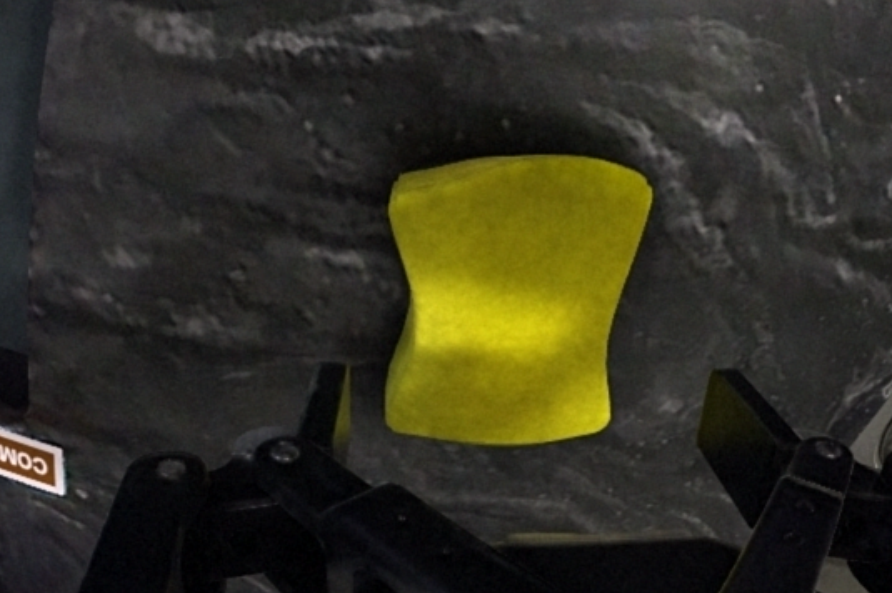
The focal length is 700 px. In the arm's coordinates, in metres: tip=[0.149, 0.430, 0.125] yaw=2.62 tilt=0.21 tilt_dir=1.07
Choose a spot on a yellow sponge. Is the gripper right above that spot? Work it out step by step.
Yellow sponge: at (527, 247)
Where the gripper would land: (509, 303)
Offset right in the picture ≈ 0.004 m
Offset up in the picture ≈ 0.016 m
Picture right, in the arm's axes = (cos(yaw), sin(yaw)) = (cos(2.62), sin(2.62)) = (-0.867, 0.498)
Picture up, in the arm's axes = (-sin(yaw), cos(yaw)) = (-0.498, -0.867)
Move = offset right × picture right + offset up × picture up = 0.004 × (-0.867, 0.498) + 0.016 × (-0.498, -0.867) = (-0.011, -0.012) m
Target = tip + move = (0.149, 0.430) + (-0.011, -0.012) = (0.138, 0.418) m
Length of the move = √((-0.011)² + (-0.012)²) = 0.016 m
Lined up (within 0.02 m)? 0.016 < 0.02, so yes
